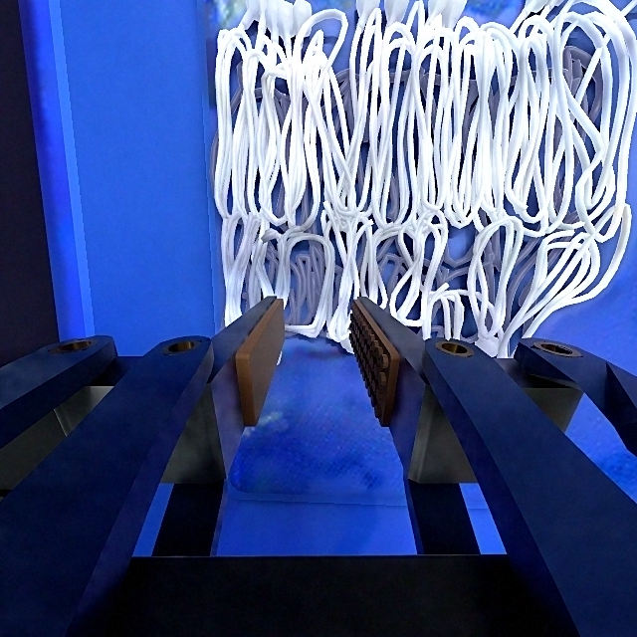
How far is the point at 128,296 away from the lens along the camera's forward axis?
10.9 cm

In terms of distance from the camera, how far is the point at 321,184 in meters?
0.160

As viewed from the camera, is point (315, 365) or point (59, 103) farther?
point (315, 365)

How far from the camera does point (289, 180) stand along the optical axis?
14.8 cm

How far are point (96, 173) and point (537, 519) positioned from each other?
0.156 meters

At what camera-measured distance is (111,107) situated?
0.101 meters

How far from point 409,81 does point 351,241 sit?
0.104m

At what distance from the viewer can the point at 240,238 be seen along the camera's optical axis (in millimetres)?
162

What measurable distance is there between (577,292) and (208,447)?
225mm

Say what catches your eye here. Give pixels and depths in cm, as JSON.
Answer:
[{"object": "white looped cord", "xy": [426, 324], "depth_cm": 15.3}]

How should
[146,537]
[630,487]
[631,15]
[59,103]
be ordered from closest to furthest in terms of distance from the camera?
1. [59,103]
2. [146,537]
3. [631,15]
4. [630,487]

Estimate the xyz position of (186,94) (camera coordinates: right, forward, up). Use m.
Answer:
(-0.085, 0.142, 0.145)

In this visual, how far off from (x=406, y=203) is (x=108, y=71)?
165mm

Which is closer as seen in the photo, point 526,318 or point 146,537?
point 146,537

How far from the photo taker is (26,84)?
0.492 feet

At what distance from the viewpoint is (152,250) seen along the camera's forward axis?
12.1cm

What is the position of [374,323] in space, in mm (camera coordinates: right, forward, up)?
(17, 67, -2)

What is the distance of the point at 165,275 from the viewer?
0.128 m
